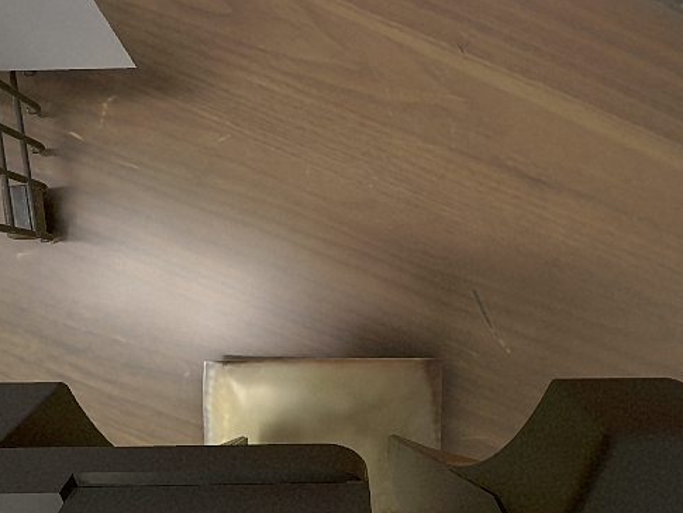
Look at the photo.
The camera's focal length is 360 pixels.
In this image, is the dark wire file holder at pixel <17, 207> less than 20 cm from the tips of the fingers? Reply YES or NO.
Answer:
YES.
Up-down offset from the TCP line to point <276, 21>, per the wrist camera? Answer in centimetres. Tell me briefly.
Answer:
That's 16.8 cm up, gripper frame.
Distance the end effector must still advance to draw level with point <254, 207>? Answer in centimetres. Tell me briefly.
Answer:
7.6 cm more.
